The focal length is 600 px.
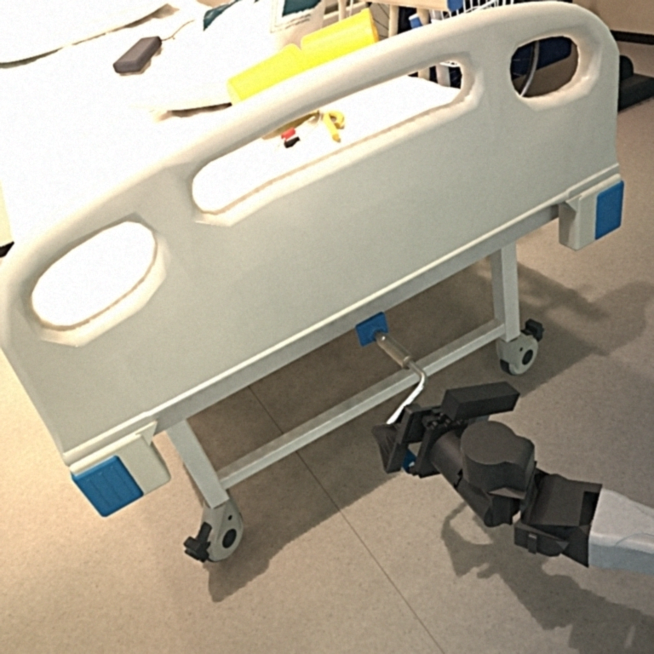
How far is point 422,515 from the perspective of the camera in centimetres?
117.2

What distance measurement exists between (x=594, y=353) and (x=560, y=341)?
8.5 cm

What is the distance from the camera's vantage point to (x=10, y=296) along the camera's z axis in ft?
2.102

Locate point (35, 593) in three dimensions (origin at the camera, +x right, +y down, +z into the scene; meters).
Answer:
(-0.599, 0.549, 1.239)

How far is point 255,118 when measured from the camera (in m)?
0.672

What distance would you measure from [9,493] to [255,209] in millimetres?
1164

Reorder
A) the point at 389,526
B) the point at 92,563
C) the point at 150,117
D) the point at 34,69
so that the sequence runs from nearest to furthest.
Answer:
the point at 389,526 < the point at 92,563 < the point at 150,117 < the point at 34,69

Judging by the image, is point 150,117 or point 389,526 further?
point 150,117

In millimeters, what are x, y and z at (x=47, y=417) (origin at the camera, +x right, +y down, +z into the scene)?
(-339, 110, 730)

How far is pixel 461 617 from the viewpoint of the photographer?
100.8cm

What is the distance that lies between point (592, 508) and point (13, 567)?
121.4 cm

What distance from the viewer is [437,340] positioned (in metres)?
1.552

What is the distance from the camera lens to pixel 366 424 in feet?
4.548

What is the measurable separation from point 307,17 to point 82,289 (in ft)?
2.945

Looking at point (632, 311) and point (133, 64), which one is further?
point (133, 64)

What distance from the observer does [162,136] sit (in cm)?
131.2

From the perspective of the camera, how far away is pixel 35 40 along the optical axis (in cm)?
199.7
